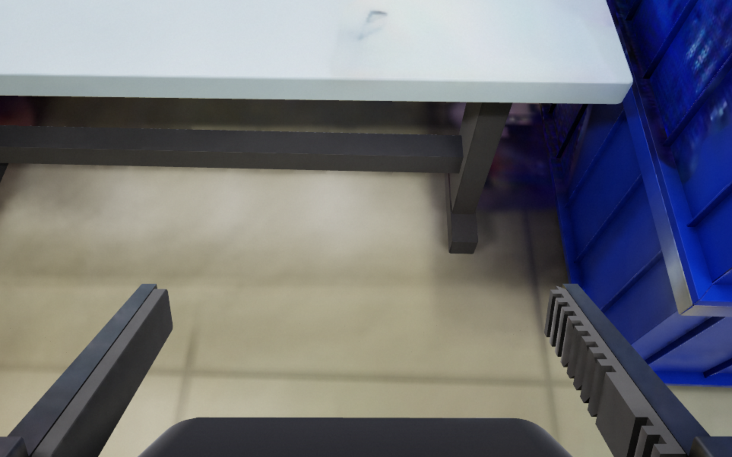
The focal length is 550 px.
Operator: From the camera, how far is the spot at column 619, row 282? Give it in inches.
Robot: 28.2 inches
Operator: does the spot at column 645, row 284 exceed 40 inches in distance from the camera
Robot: no
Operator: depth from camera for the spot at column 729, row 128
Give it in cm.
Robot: 50.7 centimeters
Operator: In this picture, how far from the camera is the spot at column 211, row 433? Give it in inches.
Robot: 1.2 inches
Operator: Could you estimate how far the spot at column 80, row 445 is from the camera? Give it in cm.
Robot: 9.1 centimeters
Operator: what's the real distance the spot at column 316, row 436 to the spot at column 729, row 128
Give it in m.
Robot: 0.592 meters
